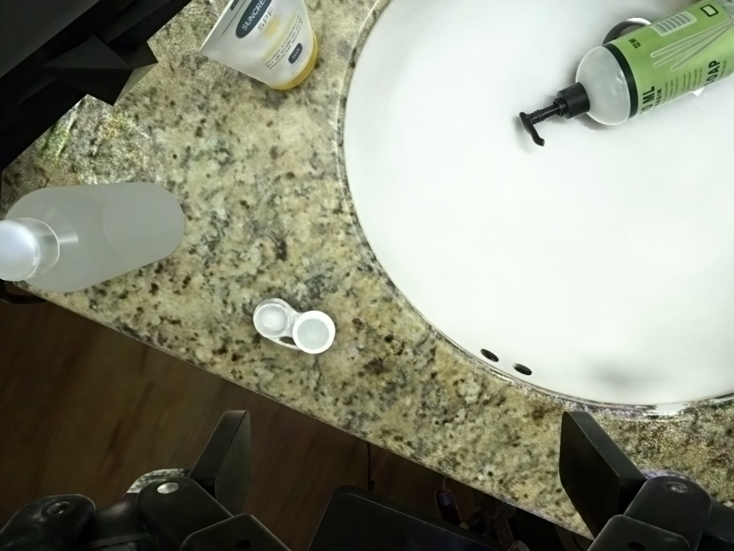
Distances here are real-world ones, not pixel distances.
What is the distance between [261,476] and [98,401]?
441mm

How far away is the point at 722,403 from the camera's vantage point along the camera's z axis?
435mm

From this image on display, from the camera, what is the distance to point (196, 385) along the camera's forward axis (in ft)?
4.463

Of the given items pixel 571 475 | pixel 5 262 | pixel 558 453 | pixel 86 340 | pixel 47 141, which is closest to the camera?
pixel 571 475

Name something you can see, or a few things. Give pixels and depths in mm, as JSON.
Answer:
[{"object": "translucent bottle", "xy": [148, 216], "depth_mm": 354}, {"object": "white tube", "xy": [268, 36], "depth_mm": 287}]

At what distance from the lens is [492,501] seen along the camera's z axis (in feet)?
2.129

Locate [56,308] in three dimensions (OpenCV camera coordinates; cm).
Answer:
(-73.4, 7.9, 133.3)

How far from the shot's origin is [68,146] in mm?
408

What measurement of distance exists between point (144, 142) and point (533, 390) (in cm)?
34.5

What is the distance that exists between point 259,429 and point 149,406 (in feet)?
0.898

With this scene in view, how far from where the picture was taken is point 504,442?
444 millimetres

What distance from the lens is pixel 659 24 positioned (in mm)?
466

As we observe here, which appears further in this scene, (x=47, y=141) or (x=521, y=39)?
(x=521, y=39)

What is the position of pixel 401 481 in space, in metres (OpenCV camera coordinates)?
(0.086, 0.508, 1.392)

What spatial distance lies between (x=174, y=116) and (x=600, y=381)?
403 mm

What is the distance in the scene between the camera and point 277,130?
0.401 m

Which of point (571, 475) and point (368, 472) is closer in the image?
point (571, 475)

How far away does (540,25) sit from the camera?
0.512m
